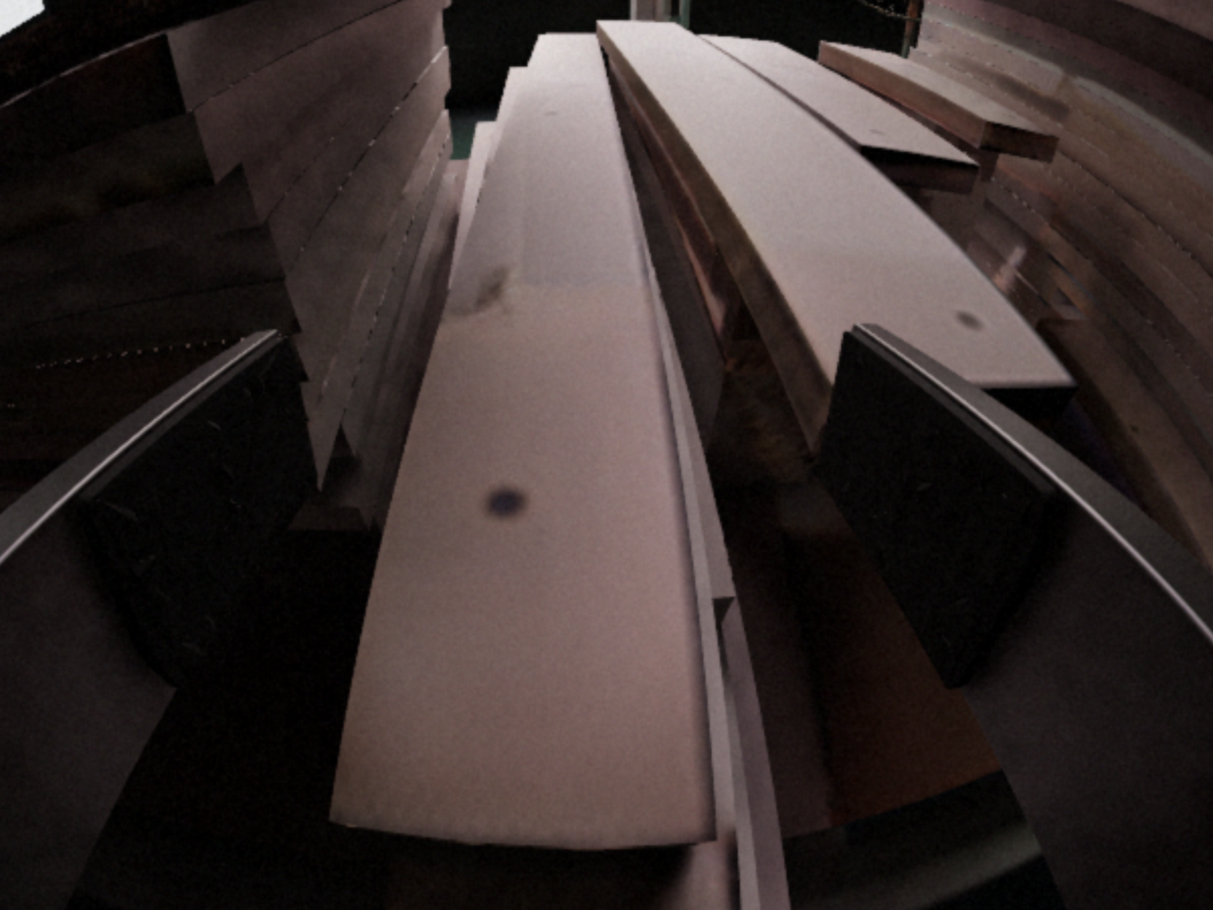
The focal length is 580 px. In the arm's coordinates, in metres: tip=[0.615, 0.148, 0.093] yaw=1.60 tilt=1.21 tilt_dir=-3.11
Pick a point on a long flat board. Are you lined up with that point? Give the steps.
Long flat board: at (546, 423)
Where the gripper would land if it went straight down: (568, 544)
Gap right in the picture ≈ -0.005 m
Gap up in the picture ≈ 0.030 m
Picture right, in the arm's axes = (cos(yaw), sin(yaw)) = (cos(1.60), sin(1.60)) = (-0.029, 1.000)
Picture up, in the arm's axes = (-sin(yaw), cos(yaw)) = (-1.000, -0.029)
Move = gap right * picture right + gap up * picture up = -0.005 * (-0.029, 1.000) + 0.030 * (-1.000, -0.029) = (-0.030, -0.006) m
Target = tip + move = (0.615, 0.148) + (-0.030, -0.006) = (0.585, 0.142) m
Length of the move = sqrt((-0.030)^2 + (-0.006)^2) = 0.031 m
Lined up (within 0.02 m)? 0.031 >= 0.02, so no
